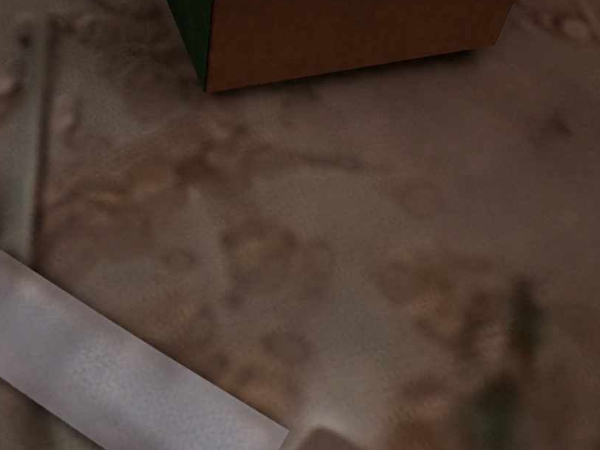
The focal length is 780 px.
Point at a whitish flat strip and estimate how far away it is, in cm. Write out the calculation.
Location: (39, 360)
Edge pixels: (73, 427), (132, 334)
Size in pixels = √((132 − 73)² + (427 − 334)²) = 110 px
True size ≈ 3.9 cm
Depth = focal length × true size / size in pixels = 780 × 3.9 / 110 = 27.7 cm
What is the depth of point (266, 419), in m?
0.268
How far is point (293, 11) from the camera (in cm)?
34.4
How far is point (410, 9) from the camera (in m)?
0.368
